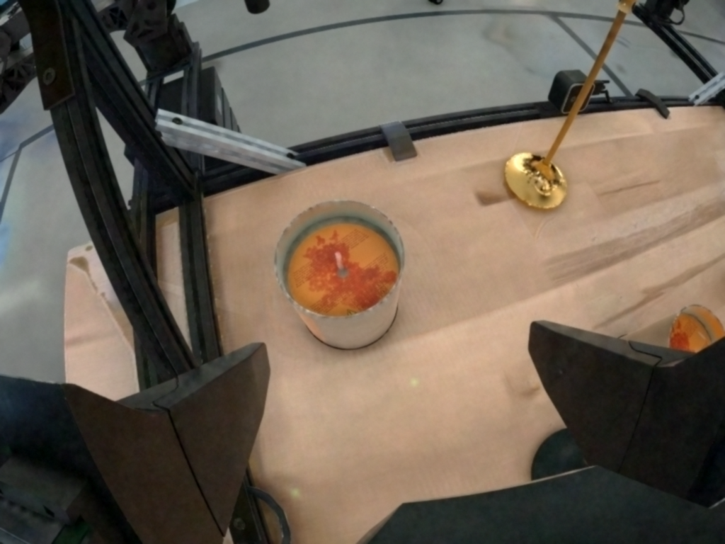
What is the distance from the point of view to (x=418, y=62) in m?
1.620

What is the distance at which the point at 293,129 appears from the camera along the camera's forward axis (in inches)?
57.61

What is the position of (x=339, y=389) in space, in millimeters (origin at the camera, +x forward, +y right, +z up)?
(270, -17, -88)

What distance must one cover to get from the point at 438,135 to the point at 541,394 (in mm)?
273

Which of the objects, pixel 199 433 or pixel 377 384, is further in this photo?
pixel 377 384

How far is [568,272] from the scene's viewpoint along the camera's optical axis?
29.9 cm

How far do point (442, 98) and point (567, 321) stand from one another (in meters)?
1.484

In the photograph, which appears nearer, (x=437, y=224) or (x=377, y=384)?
(x=377, y=384)

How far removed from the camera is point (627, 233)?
0.312 m

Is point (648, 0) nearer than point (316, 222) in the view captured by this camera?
No

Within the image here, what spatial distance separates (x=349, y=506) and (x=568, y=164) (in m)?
0.380

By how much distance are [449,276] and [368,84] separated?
1522 millimetres

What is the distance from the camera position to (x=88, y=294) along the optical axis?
0.307 m

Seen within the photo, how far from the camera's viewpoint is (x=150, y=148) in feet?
0.793

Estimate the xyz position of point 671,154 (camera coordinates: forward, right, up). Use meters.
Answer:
(0.353, 0.402, 0.153)

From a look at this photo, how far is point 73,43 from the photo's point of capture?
0.137 meters

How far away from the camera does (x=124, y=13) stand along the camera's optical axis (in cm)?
29.5
